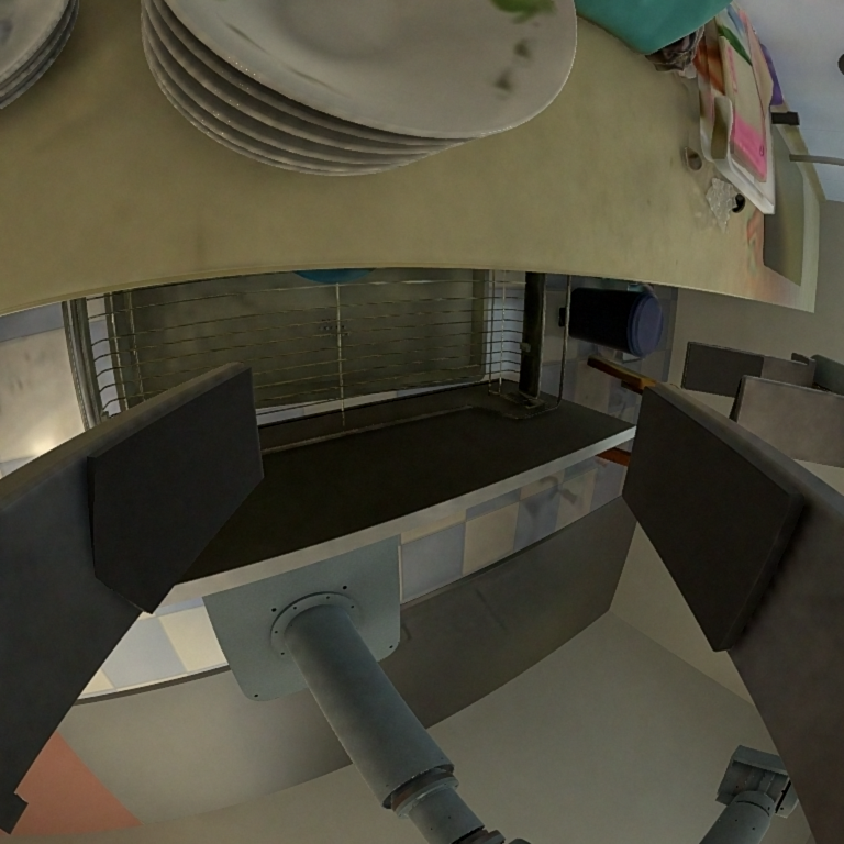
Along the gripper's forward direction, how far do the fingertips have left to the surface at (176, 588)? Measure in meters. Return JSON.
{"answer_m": 0.132}

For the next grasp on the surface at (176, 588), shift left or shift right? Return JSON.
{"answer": "left"}

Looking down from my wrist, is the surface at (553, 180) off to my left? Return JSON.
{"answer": false}

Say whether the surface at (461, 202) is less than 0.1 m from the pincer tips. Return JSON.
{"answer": false}

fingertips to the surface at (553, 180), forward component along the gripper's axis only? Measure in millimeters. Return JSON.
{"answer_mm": 297}

